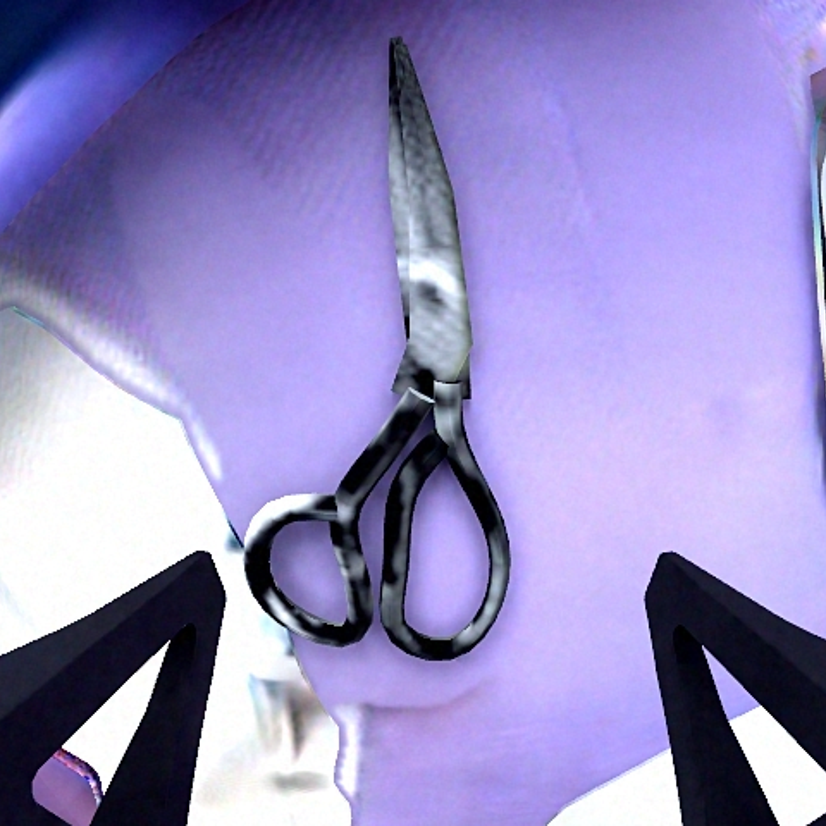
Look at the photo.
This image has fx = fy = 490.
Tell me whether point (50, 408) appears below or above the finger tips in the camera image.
above
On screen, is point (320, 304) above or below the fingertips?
above
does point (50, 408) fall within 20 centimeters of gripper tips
yes
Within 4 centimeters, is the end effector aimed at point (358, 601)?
no
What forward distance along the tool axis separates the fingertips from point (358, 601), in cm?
4.3 centimeters
